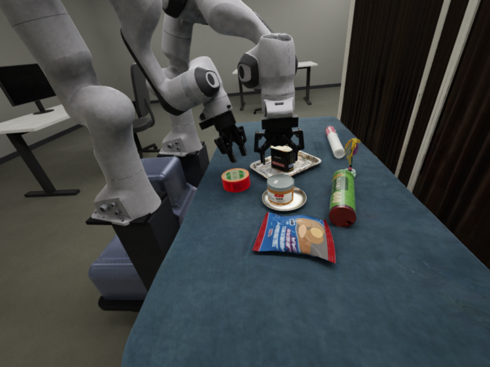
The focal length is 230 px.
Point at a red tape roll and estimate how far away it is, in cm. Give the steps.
Pixel: (240, 180)
Edge pixels: (222, 182), (249, 178)
Apparent size = √((249 − 222)² + (182 − 178)²) = 27 px
Real size ≈ 9.8 cm
Depth = focal length × real size ÷ apparent size = 230 × 9.8 ÷ 27 = 83.5 cm
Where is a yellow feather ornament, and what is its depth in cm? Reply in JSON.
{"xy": [354, 140], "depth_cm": 70.5}
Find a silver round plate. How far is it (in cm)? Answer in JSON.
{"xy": [300, 200], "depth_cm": 71.8}
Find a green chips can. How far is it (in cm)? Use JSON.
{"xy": [344, 202], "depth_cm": 59.0}
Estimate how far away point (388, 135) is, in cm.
144.3
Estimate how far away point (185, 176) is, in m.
1.207
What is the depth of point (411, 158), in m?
1.114
